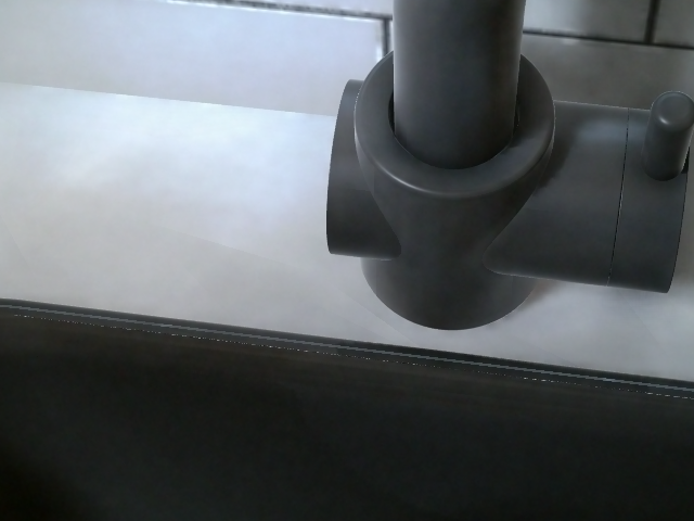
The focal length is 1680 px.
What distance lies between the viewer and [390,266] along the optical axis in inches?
12.15

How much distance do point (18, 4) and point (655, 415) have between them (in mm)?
146

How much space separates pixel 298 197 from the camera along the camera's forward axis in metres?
0.34

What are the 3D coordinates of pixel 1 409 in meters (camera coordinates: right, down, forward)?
(-0.069, 0.030, 0.334)

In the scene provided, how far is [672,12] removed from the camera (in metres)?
0.30

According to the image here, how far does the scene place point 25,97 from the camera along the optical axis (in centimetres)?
35.5

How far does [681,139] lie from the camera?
10.80 inches

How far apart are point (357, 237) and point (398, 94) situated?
0.03 m

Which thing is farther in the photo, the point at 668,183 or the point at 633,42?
the point at 633,42

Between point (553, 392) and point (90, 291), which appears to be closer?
point (553, 392)

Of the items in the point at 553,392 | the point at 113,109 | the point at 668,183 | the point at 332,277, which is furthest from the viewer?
the point at 113,109

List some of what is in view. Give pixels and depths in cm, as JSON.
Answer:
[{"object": "faucet", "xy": [568, 219], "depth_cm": 29.0}]

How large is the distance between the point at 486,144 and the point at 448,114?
13 mm

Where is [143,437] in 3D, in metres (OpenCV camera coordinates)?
(-0.041, 0.035, 0.336)

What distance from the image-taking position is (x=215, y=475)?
341 mm

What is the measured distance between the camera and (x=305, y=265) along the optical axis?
33.1 centimetres

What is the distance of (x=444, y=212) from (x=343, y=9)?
0.174 feet

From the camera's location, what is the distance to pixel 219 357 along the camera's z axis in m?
0.32
